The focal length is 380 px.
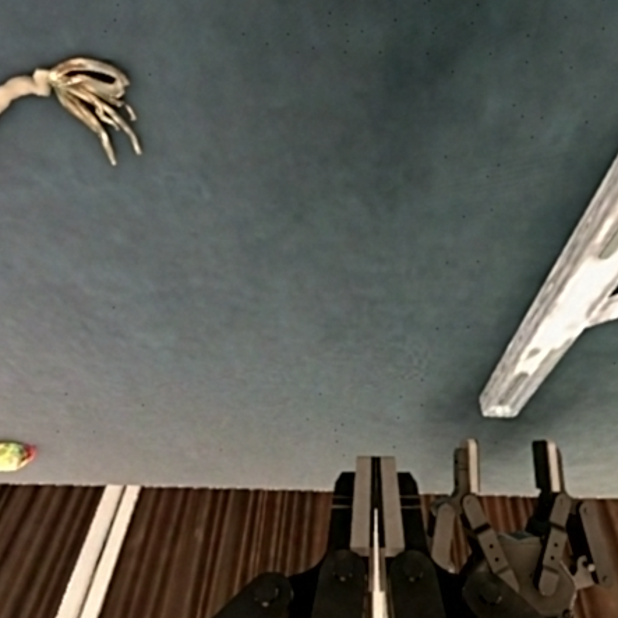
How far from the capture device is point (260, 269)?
0.743ft

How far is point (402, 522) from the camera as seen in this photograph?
10.1cm

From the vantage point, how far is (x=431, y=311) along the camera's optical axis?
0.233 metres

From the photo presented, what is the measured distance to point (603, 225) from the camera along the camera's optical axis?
160 mm

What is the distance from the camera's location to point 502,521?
668 mm

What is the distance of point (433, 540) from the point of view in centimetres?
22.9

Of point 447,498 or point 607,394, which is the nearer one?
point 447,498

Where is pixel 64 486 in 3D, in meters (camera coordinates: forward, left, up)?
(0.903, 0.529, -0.418)

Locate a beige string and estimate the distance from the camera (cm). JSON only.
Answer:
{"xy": [28, 83], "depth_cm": 17.3}

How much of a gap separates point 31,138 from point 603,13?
0.217 metres

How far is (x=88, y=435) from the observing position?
16.20 inches

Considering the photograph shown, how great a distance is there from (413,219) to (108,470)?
1.582 feet

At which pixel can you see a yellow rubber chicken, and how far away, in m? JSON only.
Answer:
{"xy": [11, 456], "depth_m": 0.422}

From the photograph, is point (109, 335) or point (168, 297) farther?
point (109, 335)

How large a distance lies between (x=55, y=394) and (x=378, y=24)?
35.4 centimetres

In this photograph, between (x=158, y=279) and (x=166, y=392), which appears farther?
(x=166, y=392)

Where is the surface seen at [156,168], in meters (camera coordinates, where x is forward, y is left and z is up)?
(0.193, 0.061, 0.055)

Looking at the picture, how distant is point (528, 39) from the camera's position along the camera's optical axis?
13.8cm

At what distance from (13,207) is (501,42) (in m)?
0.221
